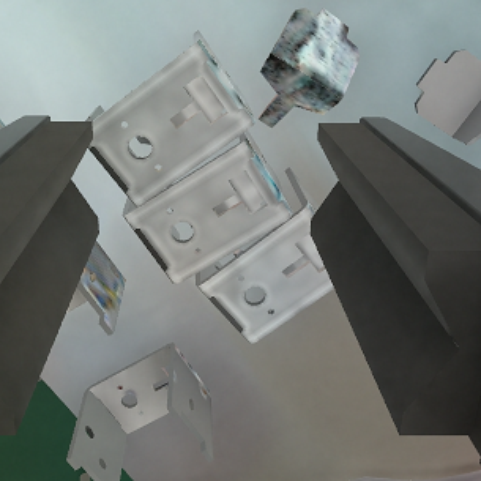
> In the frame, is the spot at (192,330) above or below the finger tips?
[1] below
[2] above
1
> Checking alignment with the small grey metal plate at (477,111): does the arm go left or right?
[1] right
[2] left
1
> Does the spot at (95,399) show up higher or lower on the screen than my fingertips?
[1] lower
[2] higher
1
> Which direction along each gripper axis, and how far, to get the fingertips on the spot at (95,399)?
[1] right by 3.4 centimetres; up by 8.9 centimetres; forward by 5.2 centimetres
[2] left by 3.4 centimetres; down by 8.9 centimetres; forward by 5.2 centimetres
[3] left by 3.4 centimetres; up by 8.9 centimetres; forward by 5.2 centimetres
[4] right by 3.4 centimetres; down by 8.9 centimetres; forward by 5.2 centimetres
2
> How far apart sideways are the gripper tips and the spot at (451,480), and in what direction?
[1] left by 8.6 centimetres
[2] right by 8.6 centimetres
2
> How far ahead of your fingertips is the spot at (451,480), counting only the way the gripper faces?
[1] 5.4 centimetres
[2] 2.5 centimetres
1
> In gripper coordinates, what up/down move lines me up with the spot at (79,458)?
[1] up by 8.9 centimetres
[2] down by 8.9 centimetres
2
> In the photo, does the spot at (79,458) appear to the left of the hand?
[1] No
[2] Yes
2
